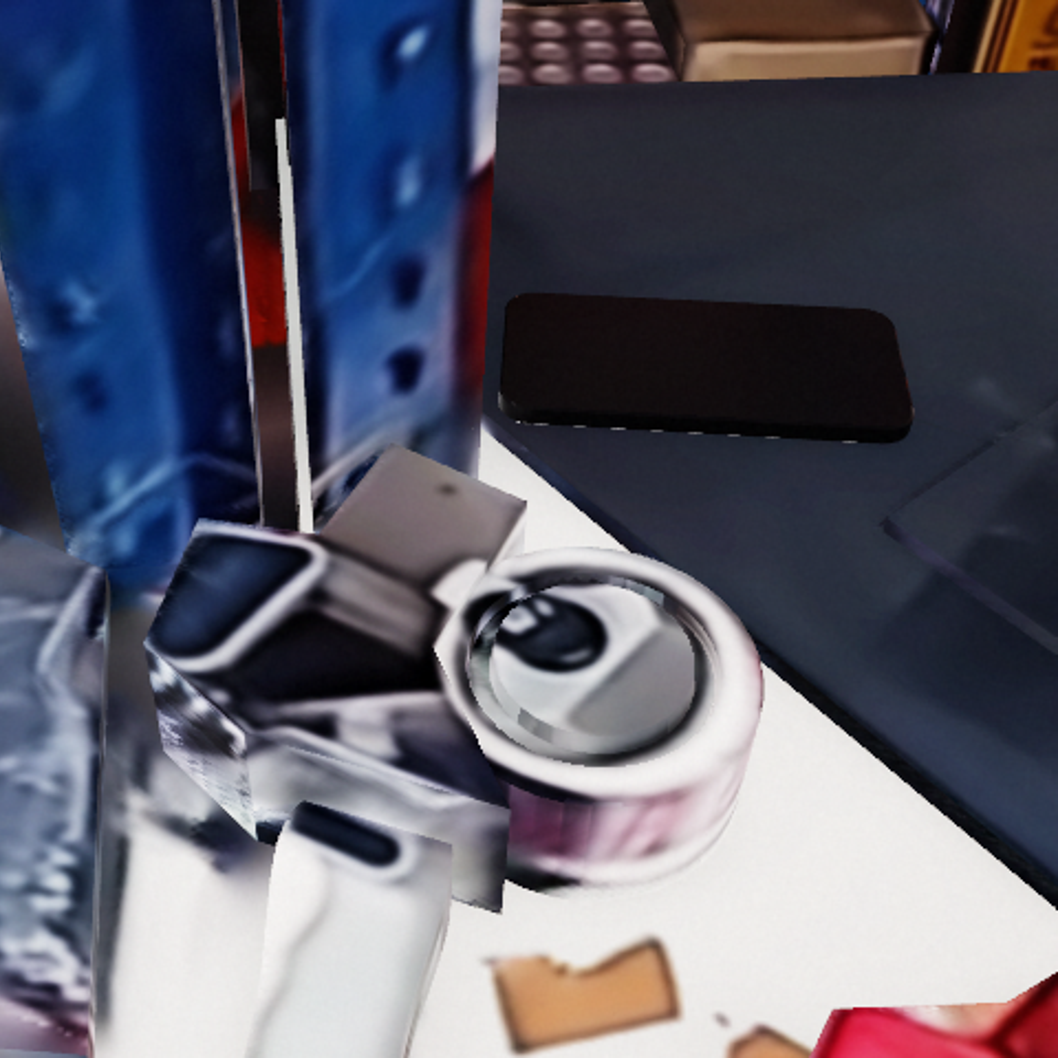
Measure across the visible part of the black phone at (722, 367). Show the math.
Physical size ≈ 15.9 cm
Edges: (502, 355), (905, 378)
Size in the image = sqrt((905 - 502)^2 + (378 - 355)^2) = 404 px
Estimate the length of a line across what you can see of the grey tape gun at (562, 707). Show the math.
Physical size ≈ 17.3 cm
Edges: (213, 800), (758, 655)
Size in the image = sqrt((758 - 213)^2 + (800 - 655)^2) = 564 px
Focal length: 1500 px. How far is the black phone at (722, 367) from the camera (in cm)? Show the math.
Distance = focal length * physical size / size in the image = 1500 * 15.9 / 404 = 59.0 cm
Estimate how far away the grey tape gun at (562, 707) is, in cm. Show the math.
Distance = focal length * physical size / size in the image = 1500 * 17.3 / 564 = 46.0 cm
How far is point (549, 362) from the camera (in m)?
0.606
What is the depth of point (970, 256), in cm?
66.8
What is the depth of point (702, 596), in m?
0.472
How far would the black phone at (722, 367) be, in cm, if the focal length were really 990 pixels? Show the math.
Distance = focal length * physical size / size in the image = 990 * 15.9 / 404 = 39.0 cm
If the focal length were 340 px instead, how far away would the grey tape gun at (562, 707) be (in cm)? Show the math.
Distance = focal length * physical size / size in the image = 340 * 17.3 / 564 = 10.4 cm
